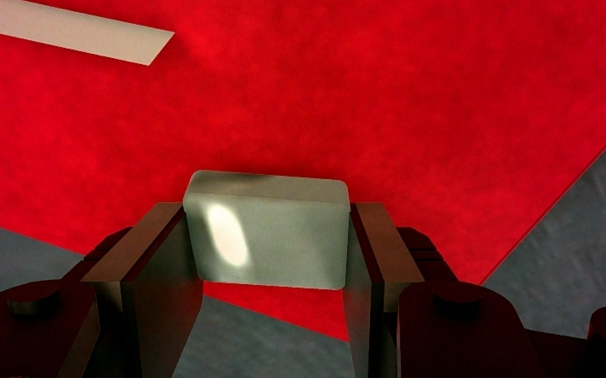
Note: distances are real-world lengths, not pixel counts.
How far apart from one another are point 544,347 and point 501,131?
0.059 m

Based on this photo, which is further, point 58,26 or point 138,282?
point 58,26

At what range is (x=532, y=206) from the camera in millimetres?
113

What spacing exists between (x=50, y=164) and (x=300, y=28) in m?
0.060

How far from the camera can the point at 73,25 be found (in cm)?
8.6

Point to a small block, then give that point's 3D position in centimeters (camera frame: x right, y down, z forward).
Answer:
[270, 212], at (-0.6, 0.4, 8.8)

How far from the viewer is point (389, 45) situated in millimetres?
96

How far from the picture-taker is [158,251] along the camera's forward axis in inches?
2.84

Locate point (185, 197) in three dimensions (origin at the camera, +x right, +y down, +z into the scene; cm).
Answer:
(-2.0, 0.1, 8.7)

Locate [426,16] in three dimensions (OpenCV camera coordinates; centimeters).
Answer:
(2.2, -3.1, 9.3)

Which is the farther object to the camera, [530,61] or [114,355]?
[530,61]

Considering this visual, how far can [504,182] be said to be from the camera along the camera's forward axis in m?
0.110

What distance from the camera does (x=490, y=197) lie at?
0.112 meters

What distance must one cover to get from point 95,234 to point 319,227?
5.7 centimetres

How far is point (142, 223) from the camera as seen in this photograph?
8.3 cm

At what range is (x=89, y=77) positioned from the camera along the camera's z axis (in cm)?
9.9

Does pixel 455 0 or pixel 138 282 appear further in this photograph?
pixel 455 0

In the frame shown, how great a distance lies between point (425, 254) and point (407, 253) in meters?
0.011
